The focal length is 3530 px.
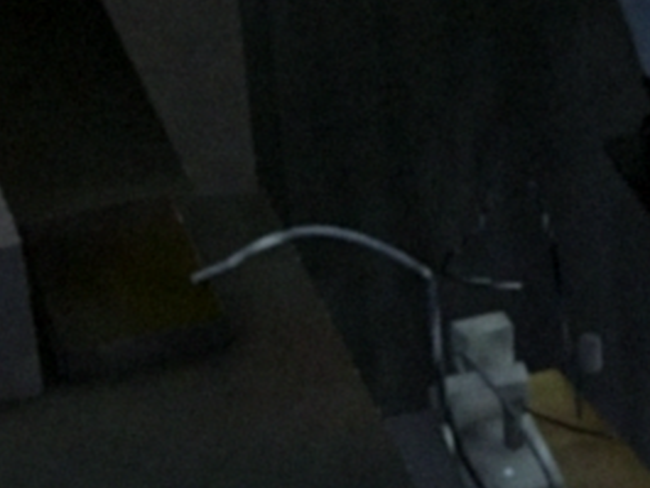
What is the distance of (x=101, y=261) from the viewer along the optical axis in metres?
3.192

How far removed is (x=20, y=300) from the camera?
3.029 m

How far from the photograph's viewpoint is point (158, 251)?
3199mm

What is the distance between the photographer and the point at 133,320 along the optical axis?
10.195ft

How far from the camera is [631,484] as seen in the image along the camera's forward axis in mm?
3294

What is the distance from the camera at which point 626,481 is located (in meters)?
3.298

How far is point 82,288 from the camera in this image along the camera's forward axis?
3157 millimetres

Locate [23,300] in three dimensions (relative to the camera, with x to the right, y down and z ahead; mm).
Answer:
(-259, 48, 3029)

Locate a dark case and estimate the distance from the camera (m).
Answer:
(141,288), 3.150 m

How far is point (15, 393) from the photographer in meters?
3.076
